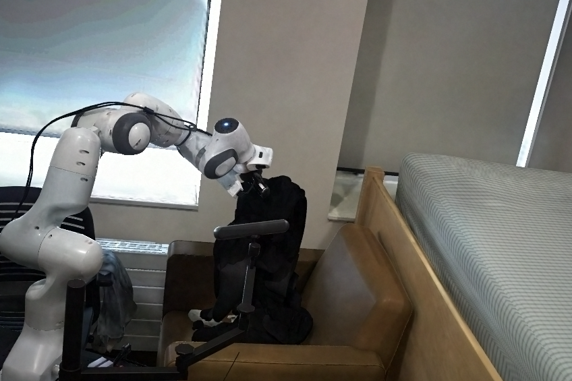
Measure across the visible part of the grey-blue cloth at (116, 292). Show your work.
Real span: about 32.6 cm
Endpoints: (112, 348), (119, 259)
Span in pixels = sqrt((119 - 112)^2 + (348 - 259)^2) = 89 px
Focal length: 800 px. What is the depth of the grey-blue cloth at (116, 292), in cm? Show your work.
Distance = focal length * real span / span in pixels = 800 * 32.6 / 89 = 293.0 cm
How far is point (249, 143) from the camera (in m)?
2.351
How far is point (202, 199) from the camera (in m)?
3.159
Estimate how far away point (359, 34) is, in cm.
301.0
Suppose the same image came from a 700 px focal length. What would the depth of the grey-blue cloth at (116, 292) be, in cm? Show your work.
Distance = focal length * real span / span in pixels = 700 * 32.6 / 89 = 256.4 cm
